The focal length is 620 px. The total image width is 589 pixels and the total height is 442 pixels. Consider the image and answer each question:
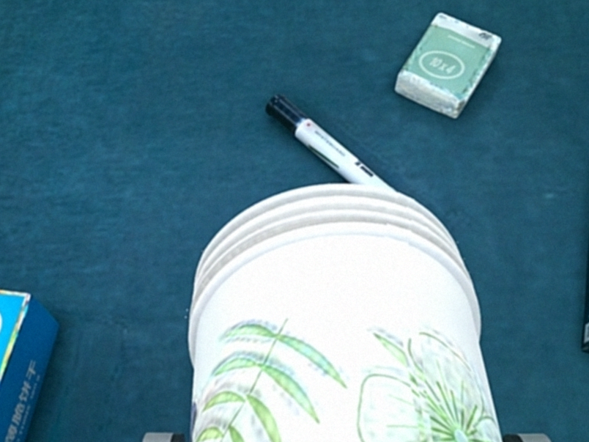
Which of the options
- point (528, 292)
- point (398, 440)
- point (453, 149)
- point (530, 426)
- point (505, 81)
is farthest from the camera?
point (505, 81)

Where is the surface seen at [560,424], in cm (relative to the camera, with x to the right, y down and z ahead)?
(15.1, 11.6, 35.6)

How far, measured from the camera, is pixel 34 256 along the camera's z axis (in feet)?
1.33

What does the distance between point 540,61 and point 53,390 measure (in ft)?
1.39

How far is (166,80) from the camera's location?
48.0 cm

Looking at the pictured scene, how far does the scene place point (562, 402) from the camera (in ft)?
1.19

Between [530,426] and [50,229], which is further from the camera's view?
[50,229]

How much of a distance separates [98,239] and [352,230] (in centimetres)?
32.0

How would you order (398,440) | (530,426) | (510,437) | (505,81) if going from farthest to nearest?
(505,81)
(530,426)
(510,437)
(398,440)

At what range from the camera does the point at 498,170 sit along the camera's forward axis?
44.2 centimetres

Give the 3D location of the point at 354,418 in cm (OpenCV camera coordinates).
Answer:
(0.9, 2.9, 9.2)

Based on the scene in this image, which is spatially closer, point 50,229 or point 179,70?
point 50,229

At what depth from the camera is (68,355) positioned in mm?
372

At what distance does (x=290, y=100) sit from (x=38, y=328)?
0.24 m

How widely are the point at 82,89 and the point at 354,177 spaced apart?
0.721 feet

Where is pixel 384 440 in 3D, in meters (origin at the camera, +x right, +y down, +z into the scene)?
(0.013, 0.032, 0.090)

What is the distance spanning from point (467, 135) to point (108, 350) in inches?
11.33

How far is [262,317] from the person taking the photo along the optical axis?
4.51 inches

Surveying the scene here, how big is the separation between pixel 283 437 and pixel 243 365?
0.02 metres

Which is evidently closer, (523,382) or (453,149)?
(523,382)

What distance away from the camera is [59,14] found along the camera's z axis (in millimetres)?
514

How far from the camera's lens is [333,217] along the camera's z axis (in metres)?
0.13

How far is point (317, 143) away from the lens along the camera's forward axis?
43.5 centimetres
